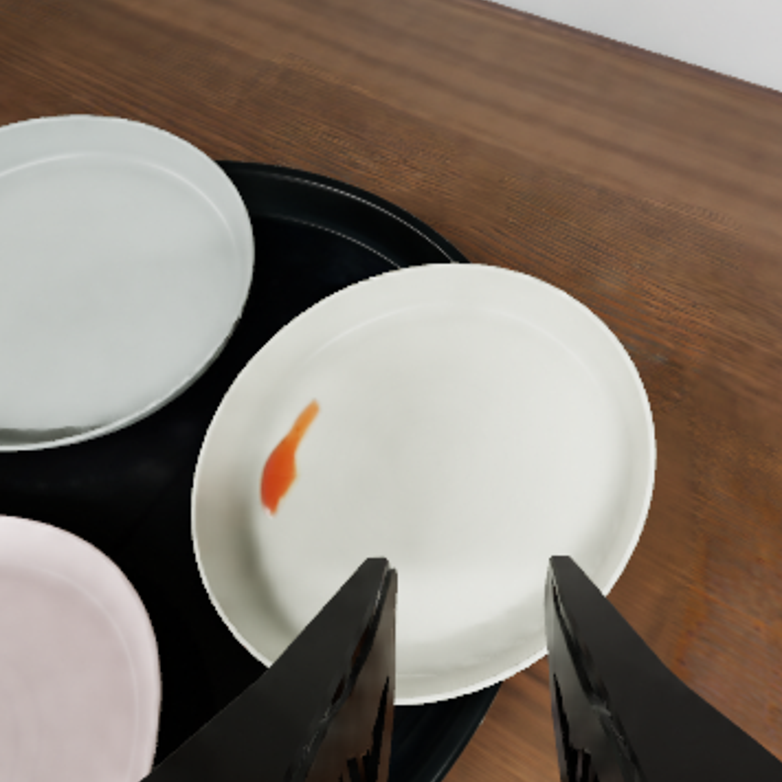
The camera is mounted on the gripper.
Which way and how far, horizontally and vertically, to line the fingers up with point <640, 168>? Report lengths in m. Reply in plain English. Answer: The in-plane displacement between the gripper axis and point <640, 168> amounts to 0.104 m to the right and 0.021 m up.
Determine the axial distance between the fingertips and the light grey plate near <29, 286>. Report lengths in m. Reply in plain English. Answer: The approach-axis offset between the TCP and the light grey plate near <29, 286> is 0.218 m.
How far is it, along the gripper's heading, from the fingertips to point <352, 512>? Report lengths in m. Reply in plain English. Answer: Along the tool axis, point <352, 512> sits beyond the tool tip by 0.121 m.
